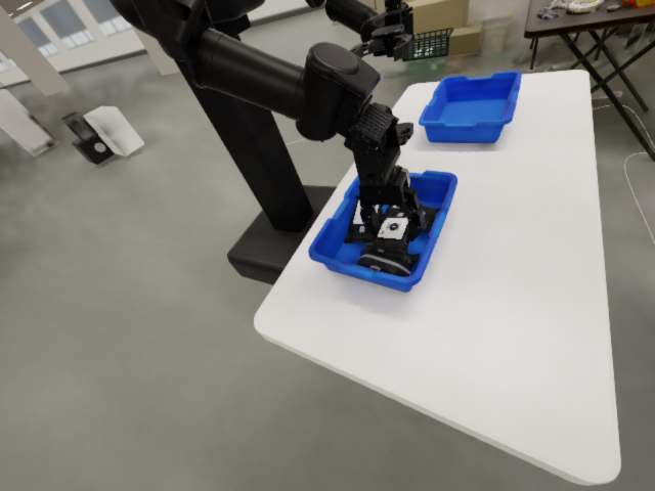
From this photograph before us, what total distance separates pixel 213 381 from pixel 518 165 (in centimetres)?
150.2

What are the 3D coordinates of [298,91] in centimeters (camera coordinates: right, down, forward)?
(-4.2, -22.3, 40.4)

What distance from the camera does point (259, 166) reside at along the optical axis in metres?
1.04

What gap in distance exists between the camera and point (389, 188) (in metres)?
0.49

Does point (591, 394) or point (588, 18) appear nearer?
point (591, 394)

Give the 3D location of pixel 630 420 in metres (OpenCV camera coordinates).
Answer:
(0.978, 0.566, 0.901)

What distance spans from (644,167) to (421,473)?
1.97 metres

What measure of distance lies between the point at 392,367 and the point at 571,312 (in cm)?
30.4

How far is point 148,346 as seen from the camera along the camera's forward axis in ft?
5.26

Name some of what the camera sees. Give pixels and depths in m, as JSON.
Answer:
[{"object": "side table", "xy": [596, 21], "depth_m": 1.182}, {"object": "black pouch", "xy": [390, 237], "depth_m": 0.574}, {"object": "blue bin", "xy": [450, 101], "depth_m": 1.005}]

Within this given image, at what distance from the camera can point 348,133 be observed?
0.42m

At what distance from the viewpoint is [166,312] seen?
174.5cm

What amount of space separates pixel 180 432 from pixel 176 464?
0.12 m

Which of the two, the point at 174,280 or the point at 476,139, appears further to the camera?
the point at 174,280

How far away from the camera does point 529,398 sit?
0.40 metres

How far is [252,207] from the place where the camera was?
7.473ft

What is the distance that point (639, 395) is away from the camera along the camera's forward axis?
93.6 cm

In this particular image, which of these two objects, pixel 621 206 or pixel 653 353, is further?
pixel 621 206
